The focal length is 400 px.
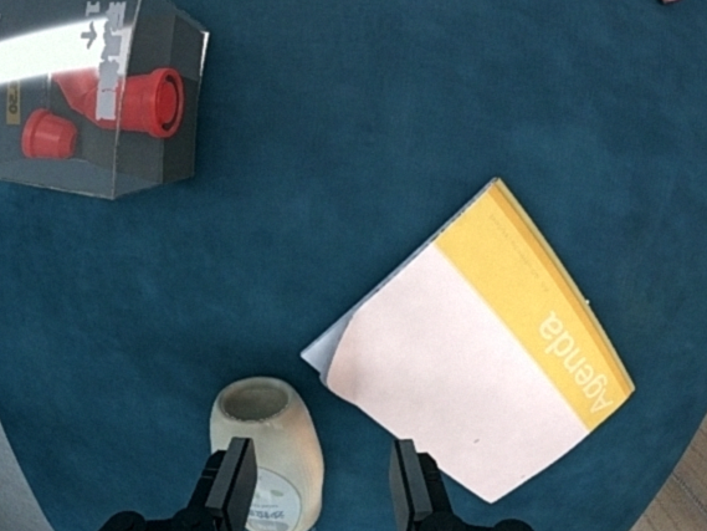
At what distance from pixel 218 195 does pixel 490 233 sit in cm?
14.4

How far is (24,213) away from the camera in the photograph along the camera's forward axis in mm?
193

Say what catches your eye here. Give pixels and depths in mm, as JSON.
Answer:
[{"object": "booklet", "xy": [528, 378], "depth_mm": 227}, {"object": "clear box", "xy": [76, 127], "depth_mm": 112}, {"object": "transparent box", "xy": [179, 154], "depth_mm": 167}]

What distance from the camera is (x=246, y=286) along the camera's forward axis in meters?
0.212

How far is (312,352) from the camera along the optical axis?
0.220 meters

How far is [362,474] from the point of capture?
0.851 ft

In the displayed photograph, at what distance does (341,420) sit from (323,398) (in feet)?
0.071

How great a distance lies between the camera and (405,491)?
0.102m

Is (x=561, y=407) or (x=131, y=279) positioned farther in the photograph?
(x=561, y=407)

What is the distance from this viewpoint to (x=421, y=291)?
0.206m

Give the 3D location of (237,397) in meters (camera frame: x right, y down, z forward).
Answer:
(-0.068, 0.078, 0.218)

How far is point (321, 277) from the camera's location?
212 mm

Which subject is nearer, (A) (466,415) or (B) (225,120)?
(B) (225,120)

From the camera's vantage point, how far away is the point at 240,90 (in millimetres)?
180

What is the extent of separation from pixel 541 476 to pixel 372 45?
1.097ft

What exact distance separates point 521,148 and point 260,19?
0.152m

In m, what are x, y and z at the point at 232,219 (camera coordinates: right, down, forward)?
(-0.063, -0.024, 0.200)

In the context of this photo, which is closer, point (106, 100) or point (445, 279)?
point (106, 100)
